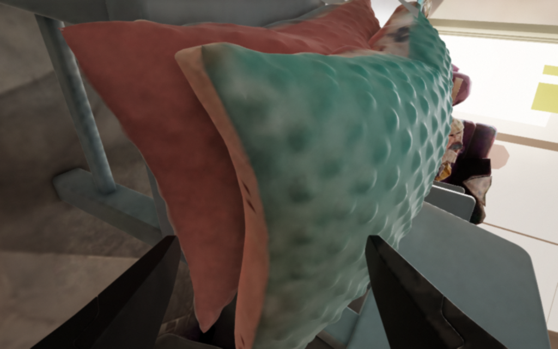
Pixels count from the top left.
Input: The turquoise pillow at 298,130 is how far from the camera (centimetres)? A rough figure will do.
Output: 12 centimeters
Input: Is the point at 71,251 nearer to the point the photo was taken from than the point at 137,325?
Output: no
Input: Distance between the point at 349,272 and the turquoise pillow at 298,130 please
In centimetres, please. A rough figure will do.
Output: 10 centimeters
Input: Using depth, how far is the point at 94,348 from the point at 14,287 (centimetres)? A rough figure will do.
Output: 53 centimeters
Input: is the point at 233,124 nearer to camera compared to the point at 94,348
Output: no
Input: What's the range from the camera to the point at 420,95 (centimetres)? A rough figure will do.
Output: 19 centimeters
